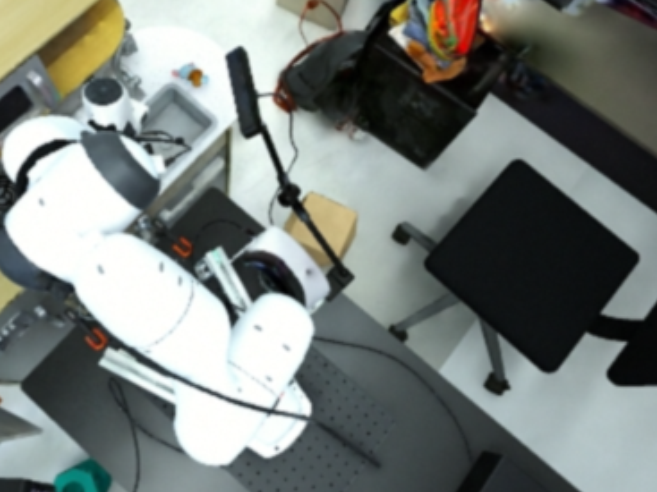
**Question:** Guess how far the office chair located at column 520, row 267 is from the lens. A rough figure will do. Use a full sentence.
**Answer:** The distance between the lens and the office chair located at column 520, row 267 is 5 feet.

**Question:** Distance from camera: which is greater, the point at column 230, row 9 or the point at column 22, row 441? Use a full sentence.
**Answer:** In this photo, of the point at column 230, row 9 and the point at column 22, row 441, the more distant one is the point at column 230, row 9.

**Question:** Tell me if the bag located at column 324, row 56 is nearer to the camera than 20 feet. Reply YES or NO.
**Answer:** YES

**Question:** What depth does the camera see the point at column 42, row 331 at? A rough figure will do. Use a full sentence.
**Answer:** From the look of it, the point at column 42, row 331 is 4 feet from the camera.

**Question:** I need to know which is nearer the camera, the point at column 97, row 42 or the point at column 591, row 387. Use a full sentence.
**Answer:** Between the point at column 591, row 387 and the point at column 97, row 42, the nearer to the camera turns out to be the point at column 97, row 42.

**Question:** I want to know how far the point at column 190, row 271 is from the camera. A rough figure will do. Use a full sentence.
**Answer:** The point at column 190, row 271 sits 4 feet from the camera.

